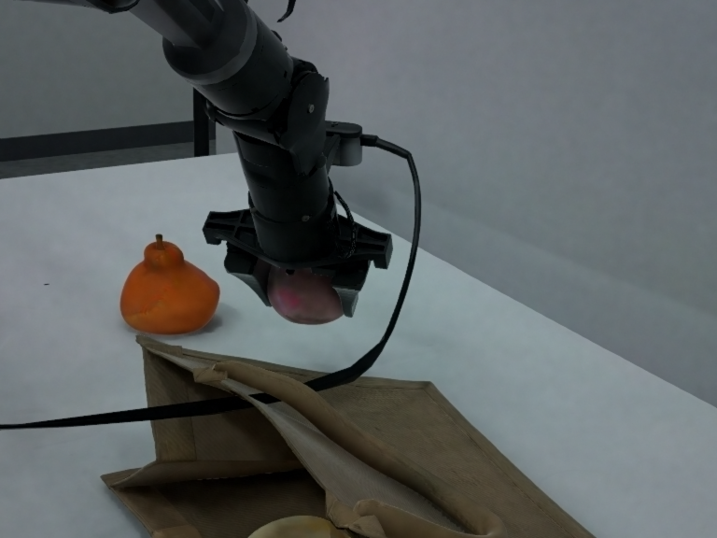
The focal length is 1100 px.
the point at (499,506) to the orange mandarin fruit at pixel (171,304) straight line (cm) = 38.8
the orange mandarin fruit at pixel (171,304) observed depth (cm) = 98.8
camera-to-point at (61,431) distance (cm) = 83.2
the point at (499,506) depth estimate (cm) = 72.9
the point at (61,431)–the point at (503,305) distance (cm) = 46.5
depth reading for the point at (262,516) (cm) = 71.8
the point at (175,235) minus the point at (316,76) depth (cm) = 56.3
